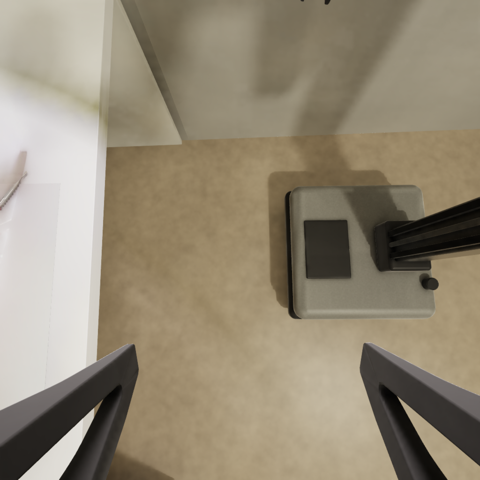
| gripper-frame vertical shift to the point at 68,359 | Down 0.20 metres. |
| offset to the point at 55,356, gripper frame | Left 0.27 metres, down 0.20 metres and forward 0.22 metres. |
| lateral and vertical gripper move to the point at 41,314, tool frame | Left 0.29 metres and down 0.15 metres. |
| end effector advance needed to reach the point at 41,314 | 0.25 metres. |
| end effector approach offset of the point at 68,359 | 0.22 metres. |
